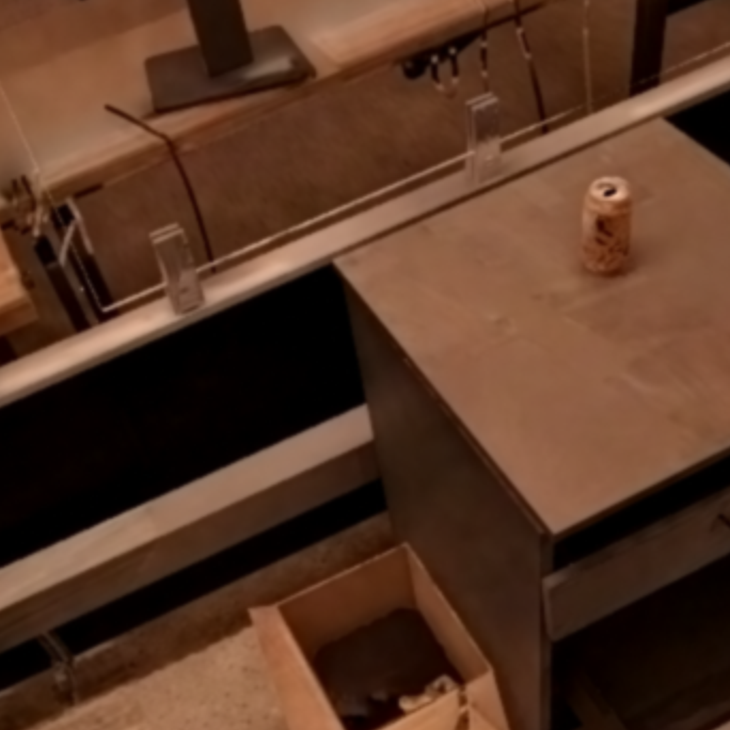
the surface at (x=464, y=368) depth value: 1.37 metres
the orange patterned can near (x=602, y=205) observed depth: 1.39 metres
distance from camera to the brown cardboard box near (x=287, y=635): 1.67 metres
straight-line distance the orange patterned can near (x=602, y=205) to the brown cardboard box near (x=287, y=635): 0.87 metres
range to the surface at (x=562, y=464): 1.22 metres
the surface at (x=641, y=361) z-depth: 1.33 metres
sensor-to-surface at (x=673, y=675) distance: 1.51 metres
